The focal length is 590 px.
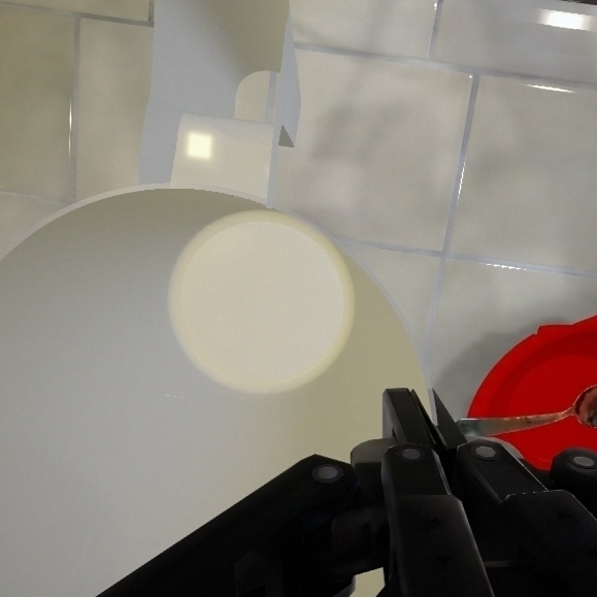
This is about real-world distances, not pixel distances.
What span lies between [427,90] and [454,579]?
0.984ft

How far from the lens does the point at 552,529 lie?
0.289 ft

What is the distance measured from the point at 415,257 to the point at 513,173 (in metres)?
0.07

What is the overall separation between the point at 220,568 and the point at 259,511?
16 millimetres

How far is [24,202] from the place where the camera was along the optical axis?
0.36m

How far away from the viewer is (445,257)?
1.143ft

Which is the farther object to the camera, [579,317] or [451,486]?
[579,317]

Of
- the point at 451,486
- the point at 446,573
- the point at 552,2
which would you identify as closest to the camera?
the point at 446,573

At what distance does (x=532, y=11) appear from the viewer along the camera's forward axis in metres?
0.32

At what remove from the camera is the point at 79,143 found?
34.9cm

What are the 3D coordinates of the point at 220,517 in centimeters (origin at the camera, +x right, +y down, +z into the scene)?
(-1.4, 3.8, 10.2)

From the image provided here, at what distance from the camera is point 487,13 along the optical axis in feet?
1.05

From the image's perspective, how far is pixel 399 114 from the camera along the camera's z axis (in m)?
0.33

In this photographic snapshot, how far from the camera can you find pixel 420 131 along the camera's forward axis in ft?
1.10

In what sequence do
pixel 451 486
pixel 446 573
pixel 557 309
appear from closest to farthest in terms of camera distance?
1. pixel 446 573
2. pixel 451 486
3. pixel 557 309

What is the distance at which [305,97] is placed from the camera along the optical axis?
33.5 centimetres

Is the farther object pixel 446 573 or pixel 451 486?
pixel 451 486

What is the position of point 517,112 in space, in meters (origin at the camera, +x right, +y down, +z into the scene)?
(0.123, -0.104, 0.329)

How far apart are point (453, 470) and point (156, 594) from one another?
0.07 meters

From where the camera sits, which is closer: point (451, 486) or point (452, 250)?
point (451, 486)

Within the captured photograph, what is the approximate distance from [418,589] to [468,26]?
1.039 feet

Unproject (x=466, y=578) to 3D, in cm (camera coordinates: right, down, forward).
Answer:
(2.3, 3.8, 7.8)

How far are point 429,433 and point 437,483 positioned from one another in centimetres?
2.6
